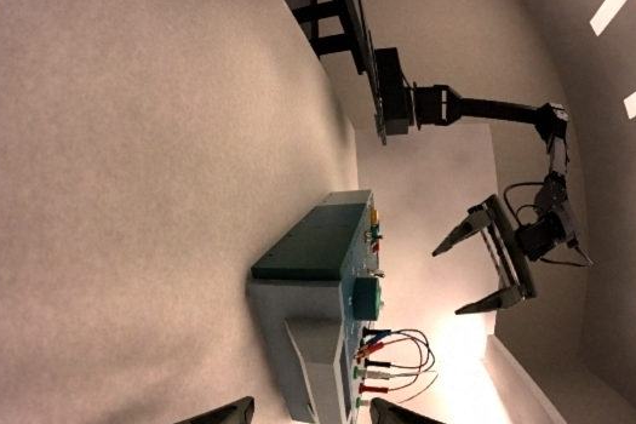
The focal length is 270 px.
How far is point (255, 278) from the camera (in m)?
0.224
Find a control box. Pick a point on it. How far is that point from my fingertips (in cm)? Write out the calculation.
Where the fingertips would meet: at (312, 407), depth: about 14.0 cm
Control box: at (341, 246), depth: about 24.0 cm
Ahead = object depth - fingertip depth = 24.0 - 14.0 = 10.0 cm
Right of the fingertips: about 2.4 cm
Down from the fingertips: about -9.1 cm
Total distance = sqrt(ahead^2 + right^2 + down^2) = sqrt(10.0^2 + 2.4^2 + (-9.1)^2) = 13.7 cm
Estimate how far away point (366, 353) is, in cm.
25.2
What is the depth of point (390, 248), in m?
0.848
